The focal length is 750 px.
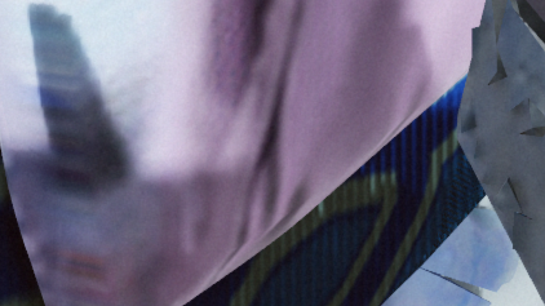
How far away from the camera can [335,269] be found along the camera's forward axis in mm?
243

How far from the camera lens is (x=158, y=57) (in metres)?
0.110

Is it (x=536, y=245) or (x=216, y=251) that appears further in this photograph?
(x=216, y=251)

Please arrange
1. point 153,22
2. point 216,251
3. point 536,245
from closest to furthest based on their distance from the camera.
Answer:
point 536,245 → point 153,22 → point 216,251

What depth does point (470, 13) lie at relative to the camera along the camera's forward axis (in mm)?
176

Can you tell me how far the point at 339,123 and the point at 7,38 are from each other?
0.071 metres

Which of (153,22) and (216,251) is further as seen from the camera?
(216,251)

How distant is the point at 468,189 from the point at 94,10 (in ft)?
0.777

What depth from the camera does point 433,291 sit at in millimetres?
648

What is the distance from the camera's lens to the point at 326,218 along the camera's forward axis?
22.9cm

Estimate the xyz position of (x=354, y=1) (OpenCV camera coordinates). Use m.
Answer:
(0.015, -0.028, 0.138)

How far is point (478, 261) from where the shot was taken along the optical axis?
0.644 m

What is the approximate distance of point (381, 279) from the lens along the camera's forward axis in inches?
10.77

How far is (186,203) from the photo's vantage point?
12.7 cm

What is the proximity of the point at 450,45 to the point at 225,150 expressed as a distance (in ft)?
0.242

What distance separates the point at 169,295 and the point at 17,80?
0.164 feet

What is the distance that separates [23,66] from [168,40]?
0.022m

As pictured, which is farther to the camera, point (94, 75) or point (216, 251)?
point (216, 251)

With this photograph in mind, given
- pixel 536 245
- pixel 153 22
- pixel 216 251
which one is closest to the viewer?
pixel 536 245

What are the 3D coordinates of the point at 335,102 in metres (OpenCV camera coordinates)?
(0.012, -0.010, 0.148)

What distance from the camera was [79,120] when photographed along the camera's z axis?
0.361 ft

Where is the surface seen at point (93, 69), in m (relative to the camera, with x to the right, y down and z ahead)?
(-0.026, -0.012, 0.107)
